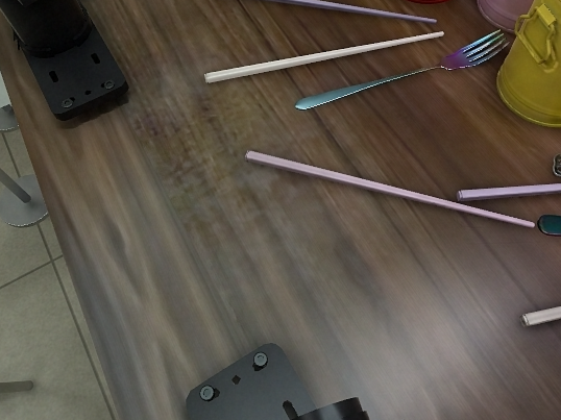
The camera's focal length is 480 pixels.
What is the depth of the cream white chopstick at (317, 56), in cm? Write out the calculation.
True size ≈ 23.6 cm
Edge pixels: (205, 78), (443, 32)
Size in the image = √((443 − 205)² + (78 − 32)²) = 242 px
Depth = focal length × true size / size in the image = 480 × 23.6 / 242 = 46.8 cm
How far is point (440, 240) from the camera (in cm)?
37.6
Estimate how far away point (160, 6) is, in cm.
51.2
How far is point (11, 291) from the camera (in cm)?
114.3
